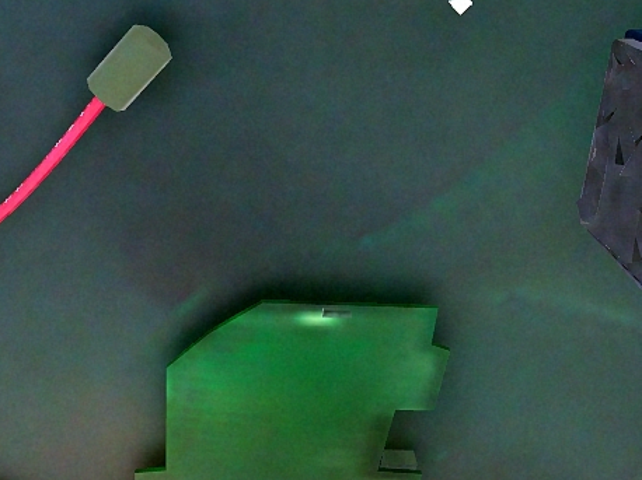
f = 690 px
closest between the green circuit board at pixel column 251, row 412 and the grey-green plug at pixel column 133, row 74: The grey-green plug.
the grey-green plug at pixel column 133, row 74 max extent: 1.5 cm.
